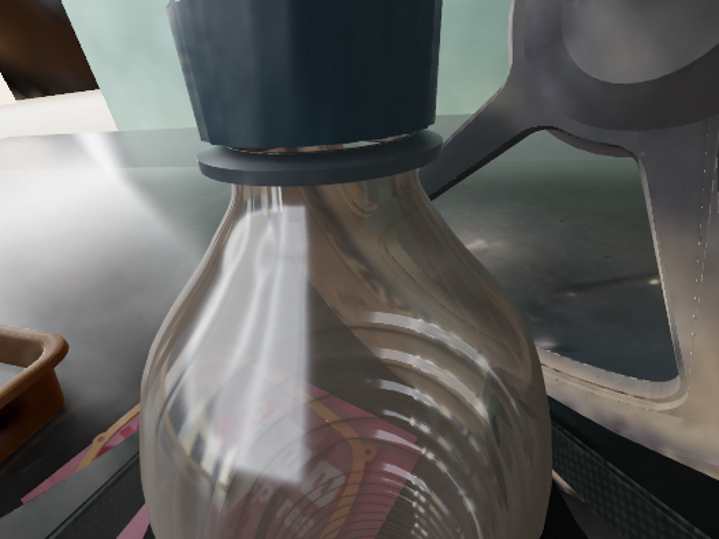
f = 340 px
The surface at (x=97, y=454) lies at roughly 0.30 metres from the camera.
From the look of it, the surface at (x=654, y=427) is 0.19 metres from the camera.
The distance from the camera to the surface at (x=611, y=382) is 0.21 metres.
